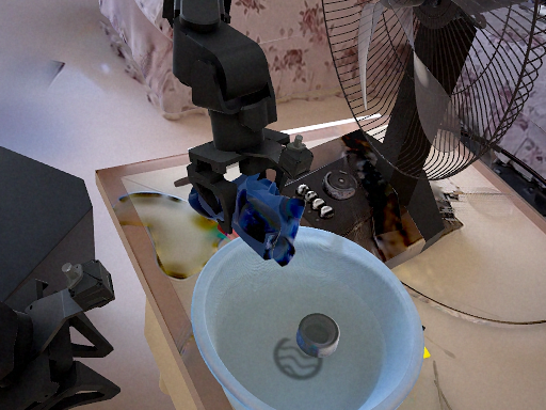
Prompt: Need to know the nearer one: the dark blue cloth located at 262,206 or the thin dark curved strip located at 543,322.
Response: dark blue cloth

Prompt: Which one is less deep in the scene, point 327,220 or point 45,178?
Response: point 327,220

Prompt: how about point 17,388, is it farther than 1 m from the camera
Yes or no?
Response: no

Prompt: How far is point 53,327 from me, looking through this camera? In metres, please. Number only.
Response: 0.416

Prompt: What's the camera depth reading for point 201,17? In metres, please. Number only.
Response: 0.593

Prompt: Quick sanity check: point 201,40 more than 0.3 m out from the camera? Yes or no?
Response: yes

Prompt: What is the direct line distance between the dark blue cloth located at 262,206 and point 45,178? In metres, please. Number only.
Response: 0.762

Prompt: What's the z-distance of point 371,171 from the camera? In metres, please. Number only.
Response: 0.916

